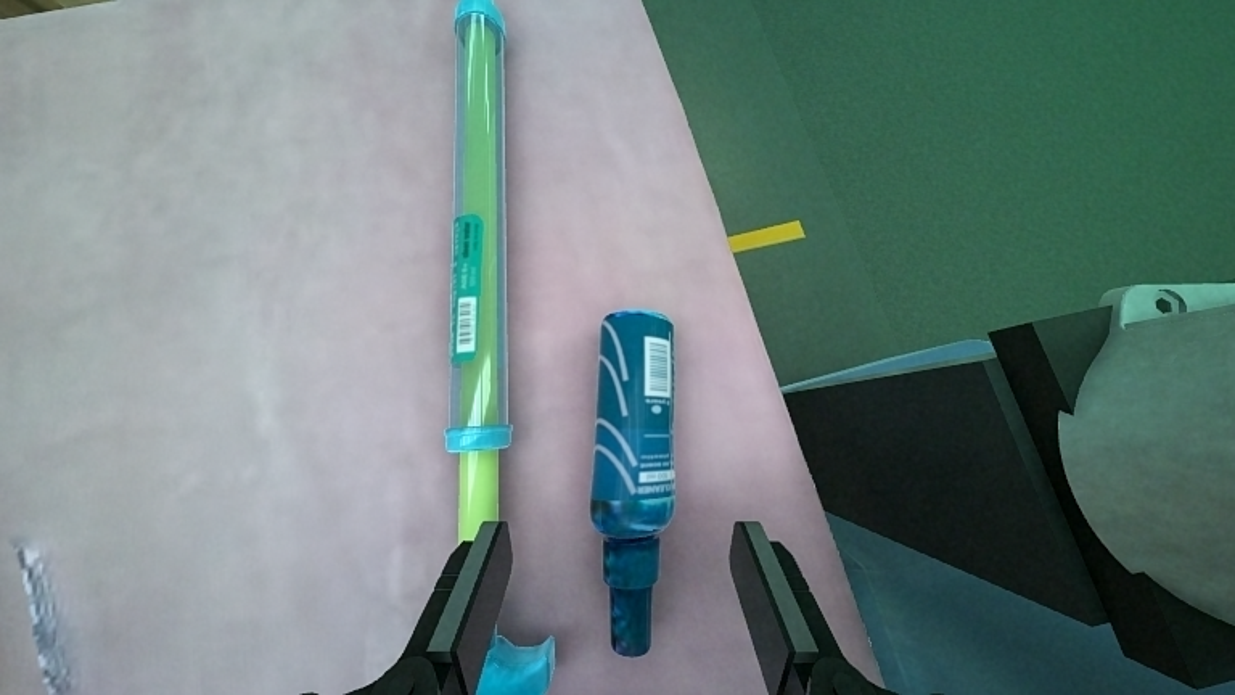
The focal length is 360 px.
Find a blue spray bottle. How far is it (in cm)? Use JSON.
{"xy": [637, 388], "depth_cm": 16.8}
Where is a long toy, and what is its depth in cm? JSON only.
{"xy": [480, 205], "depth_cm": 19.6}
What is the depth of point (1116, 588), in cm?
17.9
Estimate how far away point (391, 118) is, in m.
0.242
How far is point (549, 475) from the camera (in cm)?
19.7
